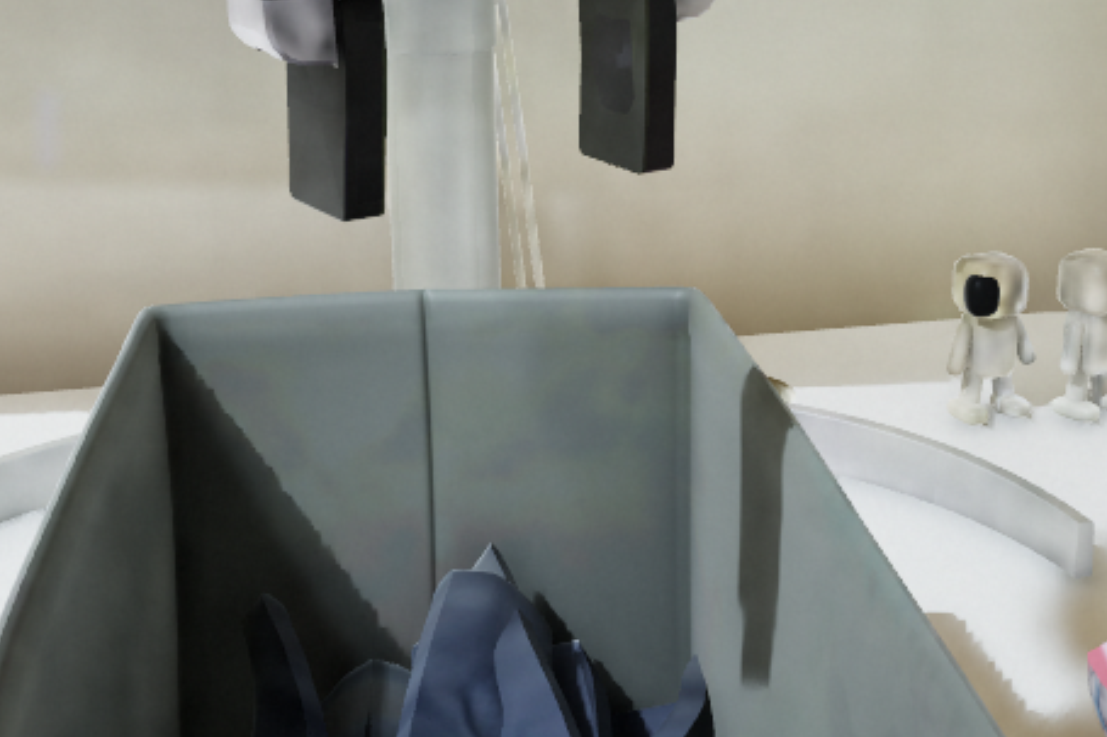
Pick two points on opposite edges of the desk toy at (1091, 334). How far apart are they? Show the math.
Actual size ≈ 6.8 cm
Edge pixels: (1090, 420), (1094, 248)
Size in the image = √((1094 - 1090)² + (420 - 248)²) = 172 px
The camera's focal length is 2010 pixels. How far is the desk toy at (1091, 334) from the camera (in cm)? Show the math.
Depth = focal length · actual size / size in the image = 2010 · 6.8 / 172 = 79.5 cm
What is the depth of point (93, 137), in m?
0.85
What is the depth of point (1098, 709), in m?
0.46
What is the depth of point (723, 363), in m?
0.47
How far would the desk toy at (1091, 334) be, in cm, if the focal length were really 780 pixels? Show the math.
Depth = focal length · actual size / size in the image = 780 · 6.8 / 172 = 30.8 cm
